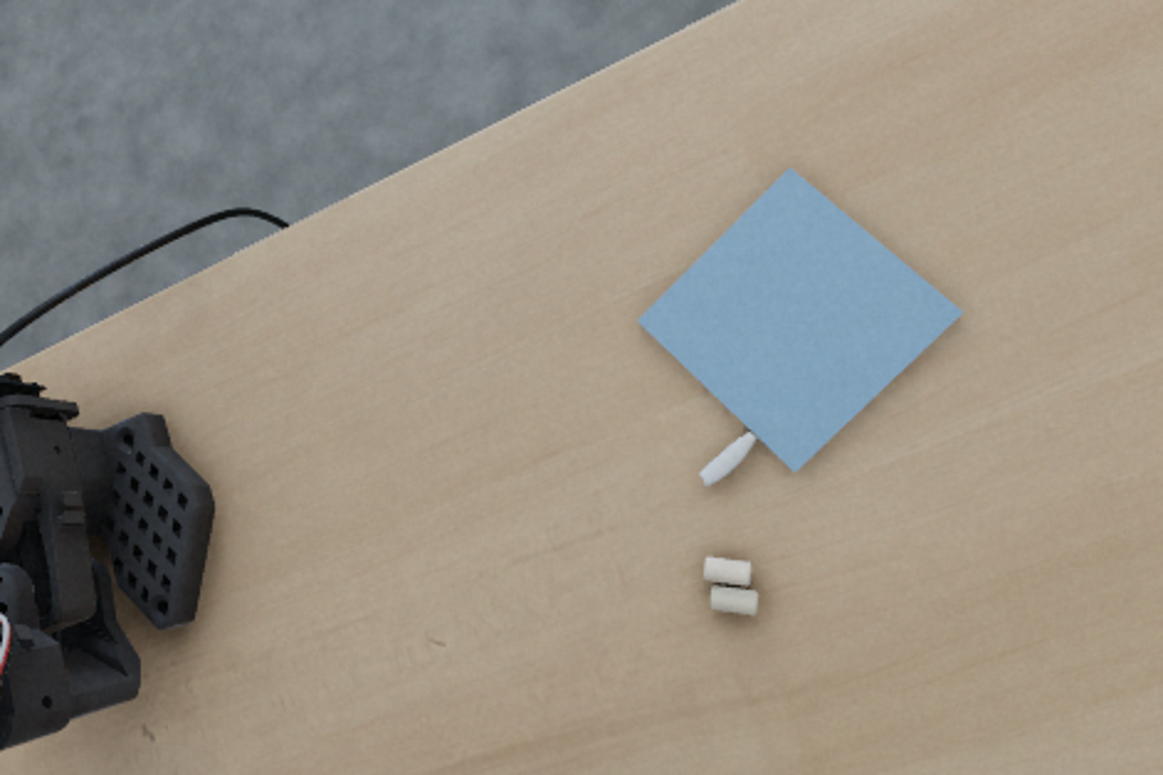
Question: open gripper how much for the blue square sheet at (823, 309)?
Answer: about 3.0 inches

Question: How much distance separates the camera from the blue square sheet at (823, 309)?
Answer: about 13.5 inches

